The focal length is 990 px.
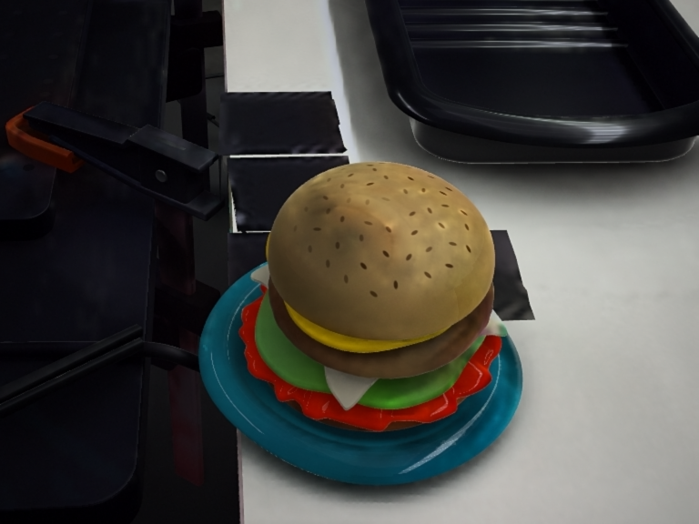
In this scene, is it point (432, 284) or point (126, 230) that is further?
point (126, 230)

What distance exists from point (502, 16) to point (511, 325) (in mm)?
233

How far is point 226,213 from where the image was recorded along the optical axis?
5.326 feet

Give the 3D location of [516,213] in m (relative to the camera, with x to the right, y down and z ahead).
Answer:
(0.067, -0.020, 0.398)

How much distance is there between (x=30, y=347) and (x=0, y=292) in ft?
0.139

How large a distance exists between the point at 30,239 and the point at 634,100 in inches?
11.23

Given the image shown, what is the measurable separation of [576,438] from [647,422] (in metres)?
0.026

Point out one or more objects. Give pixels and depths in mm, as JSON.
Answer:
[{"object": "toy hamburger", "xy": [346, 308], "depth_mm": 265}]

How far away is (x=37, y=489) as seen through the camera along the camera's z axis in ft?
1.105

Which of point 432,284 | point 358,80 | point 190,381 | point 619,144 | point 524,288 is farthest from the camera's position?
point 190,381

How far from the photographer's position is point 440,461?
0.290 metres

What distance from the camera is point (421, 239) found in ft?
0.887

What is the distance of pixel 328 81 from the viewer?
468 millimetres

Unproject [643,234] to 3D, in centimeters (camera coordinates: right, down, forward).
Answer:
(11.7, -1.1, 39.3)

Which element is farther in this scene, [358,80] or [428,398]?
[358,80]

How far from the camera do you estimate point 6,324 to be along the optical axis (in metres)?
0.395

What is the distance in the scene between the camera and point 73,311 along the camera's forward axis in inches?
15.85

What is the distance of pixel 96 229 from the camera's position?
443 mm
